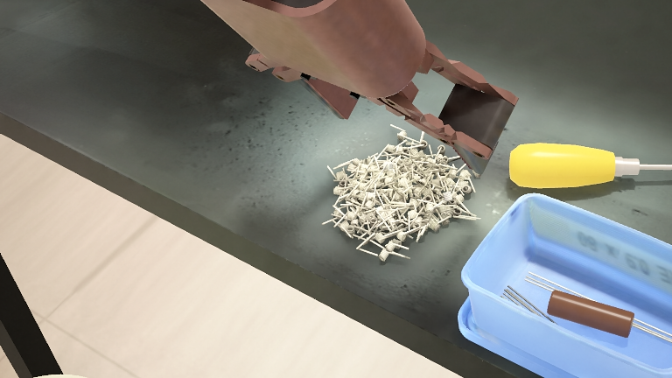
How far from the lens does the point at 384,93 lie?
40.6 cm

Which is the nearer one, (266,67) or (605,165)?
(266,67)

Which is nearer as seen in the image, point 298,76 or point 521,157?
point 298,76

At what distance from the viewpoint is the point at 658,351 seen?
1.514 feet

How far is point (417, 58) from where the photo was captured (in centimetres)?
40.4

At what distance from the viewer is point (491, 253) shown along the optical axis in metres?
0.479

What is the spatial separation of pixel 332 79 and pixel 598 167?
19.6 centimetres

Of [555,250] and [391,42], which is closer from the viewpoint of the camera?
[391,42]

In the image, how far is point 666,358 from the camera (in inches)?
18.04

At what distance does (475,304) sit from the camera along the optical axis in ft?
1.526

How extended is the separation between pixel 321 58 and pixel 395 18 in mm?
33

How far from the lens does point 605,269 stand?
1.609 feet

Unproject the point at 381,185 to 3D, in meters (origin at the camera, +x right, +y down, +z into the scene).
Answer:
(0.026, -0.002, 0.545)

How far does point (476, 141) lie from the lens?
42.8 cm

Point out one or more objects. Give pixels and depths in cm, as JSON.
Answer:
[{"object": "brown cylinder", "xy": [587, 314], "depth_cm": 46.7}, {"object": "spring", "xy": [458, 211], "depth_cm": 54.2}]

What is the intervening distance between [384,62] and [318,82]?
122mm

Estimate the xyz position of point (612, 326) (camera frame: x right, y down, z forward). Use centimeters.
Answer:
(13.3, 6.7, 46.3)

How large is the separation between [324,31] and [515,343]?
19.9 centimetres
